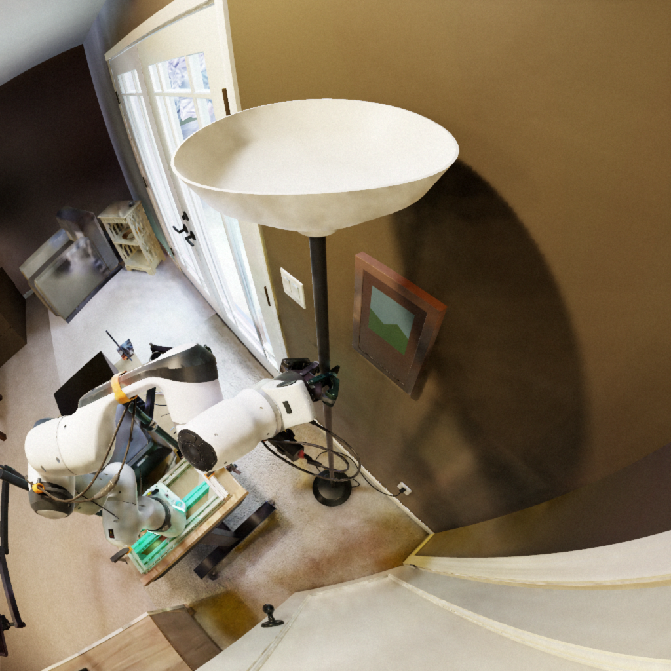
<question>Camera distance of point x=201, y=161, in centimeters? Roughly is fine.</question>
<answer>Around 30 centimeters.</answer>
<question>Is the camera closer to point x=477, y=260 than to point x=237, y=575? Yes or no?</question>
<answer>yes</answer>
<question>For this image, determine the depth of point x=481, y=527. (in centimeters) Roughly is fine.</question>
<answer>It's 93 centimeters away.</answer>
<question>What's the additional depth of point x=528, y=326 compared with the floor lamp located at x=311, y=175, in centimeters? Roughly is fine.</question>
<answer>8 centimeters, approximately.</answer>
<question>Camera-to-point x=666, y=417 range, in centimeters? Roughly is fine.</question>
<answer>I'd say 29 centimeters.</answer>
